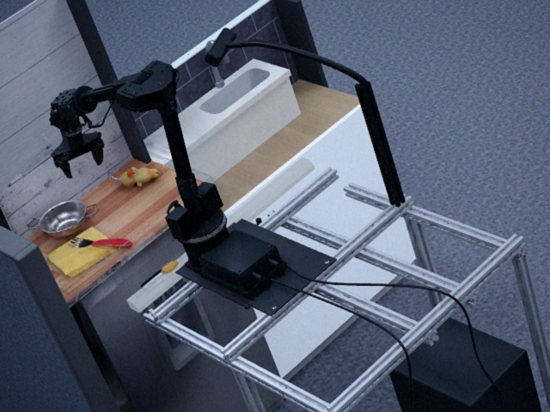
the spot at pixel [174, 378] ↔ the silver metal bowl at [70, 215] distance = 0.39 meters
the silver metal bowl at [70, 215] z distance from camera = 2.77 meters
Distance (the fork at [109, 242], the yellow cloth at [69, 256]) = 0.09 meters
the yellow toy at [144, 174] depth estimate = 2.79 meters
